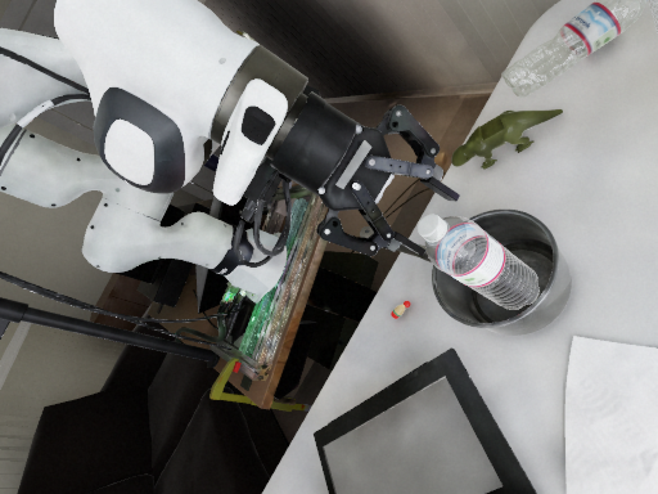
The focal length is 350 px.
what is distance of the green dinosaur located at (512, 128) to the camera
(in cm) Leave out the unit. 51.7
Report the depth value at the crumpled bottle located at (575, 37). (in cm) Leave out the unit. 50.1
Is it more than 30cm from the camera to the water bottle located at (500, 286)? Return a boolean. True
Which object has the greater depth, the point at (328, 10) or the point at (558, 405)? point at (328, 10)
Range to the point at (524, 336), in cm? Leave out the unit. 43.8
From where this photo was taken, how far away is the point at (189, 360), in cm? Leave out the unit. 200.0
